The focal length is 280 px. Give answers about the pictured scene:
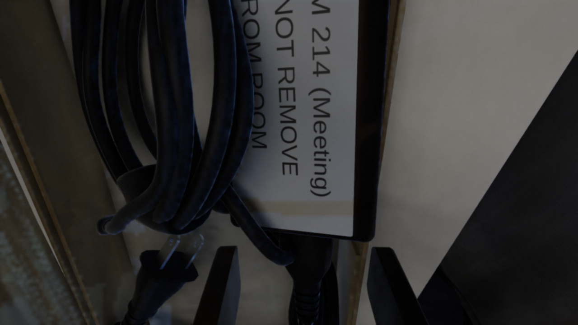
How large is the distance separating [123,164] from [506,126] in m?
0.17

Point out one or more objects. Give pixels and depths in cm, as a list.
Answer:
- black cable (325, 136): 7.4 cm

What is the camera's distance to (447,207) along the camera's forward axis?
156 millimetres

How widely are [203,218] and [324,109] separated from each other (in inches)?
1.72

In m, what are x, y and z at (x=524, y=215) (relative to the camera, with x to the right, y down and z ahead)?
(0.292, 0.066, 0.344)

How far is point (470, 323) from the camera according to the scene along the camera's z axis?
3.821ft

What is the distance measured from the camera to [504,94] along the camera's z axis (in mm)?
130

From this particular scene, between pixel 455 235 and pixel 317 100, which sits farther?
pixel 455 235

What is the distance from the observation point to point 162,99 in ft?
0.16

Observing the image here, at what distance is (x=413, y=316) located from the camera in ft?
0.22

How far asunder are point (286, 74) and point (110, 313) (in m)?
0.15

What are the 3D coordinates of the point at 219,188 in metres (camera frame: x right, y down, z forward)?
(-0.016, 0.006, 0.065)

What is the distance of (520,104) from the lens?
0.431 feet

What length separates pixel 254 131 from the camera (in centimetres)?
7.9

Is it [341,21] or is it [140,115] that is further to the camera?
[140,115]

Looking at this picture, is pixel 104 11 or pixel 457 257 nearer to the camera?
pixel 104 11

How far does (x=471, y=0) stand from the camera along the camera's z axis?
0.11 m
